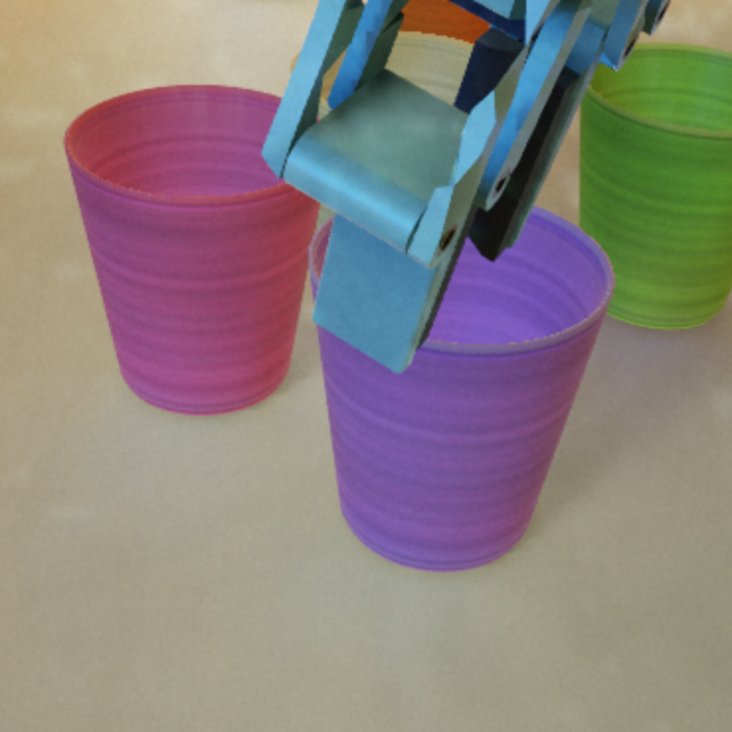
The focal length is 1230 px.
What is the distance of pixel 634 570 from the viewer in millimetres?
339

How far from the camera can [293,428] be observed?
1.255 ft

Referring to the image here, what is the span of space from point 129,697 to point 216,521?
63 millimetres

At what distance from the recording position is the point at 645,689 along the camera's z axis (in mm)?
306

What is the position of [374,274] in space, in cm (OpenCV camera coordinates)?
(0.2, -1.8, 23.5)

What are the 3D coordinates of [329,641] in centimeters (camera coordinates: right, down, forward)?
(-0.9, 7.0, 31.3)

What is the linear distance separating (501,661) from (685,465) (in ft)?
0.335

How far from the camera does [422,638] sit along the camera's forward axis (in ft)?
1.037

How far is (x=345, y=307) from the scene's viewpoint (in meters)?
0.247

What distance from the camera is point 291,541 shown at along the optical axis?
0.342m

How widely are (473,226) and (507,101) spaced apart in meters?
0.097

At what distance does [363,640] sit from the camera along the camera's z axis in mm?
315

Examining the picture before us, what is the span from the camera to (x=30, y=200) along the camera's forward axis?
491mm
